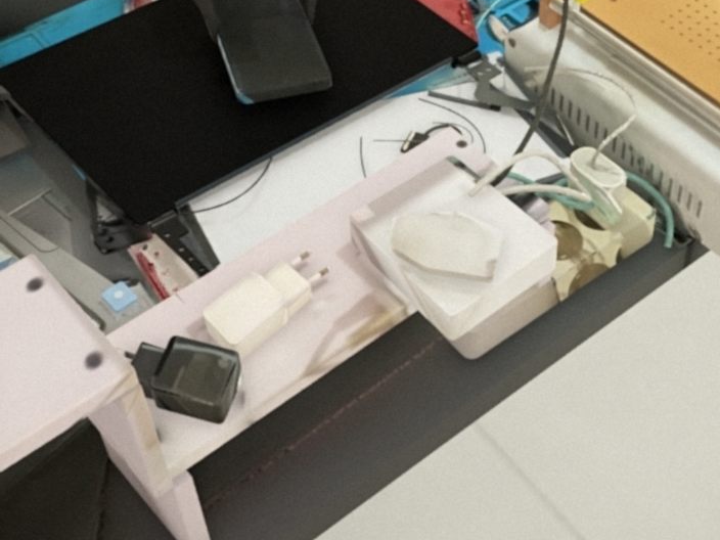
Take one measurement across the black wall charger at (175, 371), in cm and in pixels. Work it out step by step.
True size ≈ 4.5 cm
Edges: (166, 410), (185, 337)
Apparent size = √((185 − 166)² + (410 − 337)²) = 75 px
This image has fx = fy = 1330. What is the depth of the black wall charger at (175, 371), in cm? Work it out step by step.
Depth = focal length × true size / apparent size = 1330 × 4.5 / 75 = 79.8 cm
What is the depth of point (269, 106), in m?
1.077
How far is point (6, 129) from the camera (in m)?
1.095
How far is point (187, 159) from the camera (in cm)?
102.9
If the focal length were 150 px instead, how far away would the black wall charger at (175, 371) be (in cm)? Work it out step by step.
Depth = focal length × true size / apparent size = 150 × 4.5 / 75 = 9.0 cm
